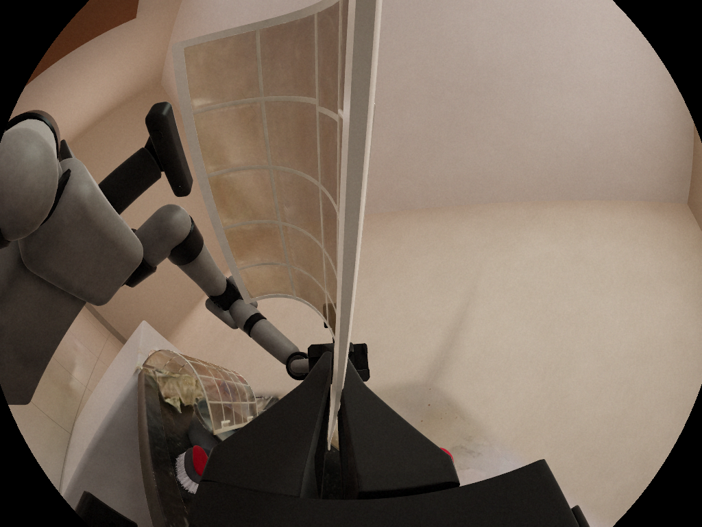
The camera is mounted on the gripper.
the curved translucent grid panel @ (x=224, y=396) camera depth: 22 inches
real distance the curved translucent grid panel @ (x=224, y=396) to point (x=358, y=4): 30 inches
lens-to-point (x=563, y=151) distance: 33 inches
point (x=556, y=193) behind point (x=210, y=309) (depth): 17 inches
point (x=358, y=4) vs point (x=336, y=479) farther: Point (x=336, y=479)
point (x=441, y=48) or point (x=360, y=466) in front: Point (x=360, y=466)
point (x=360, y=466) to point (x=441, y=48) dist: 55 inches
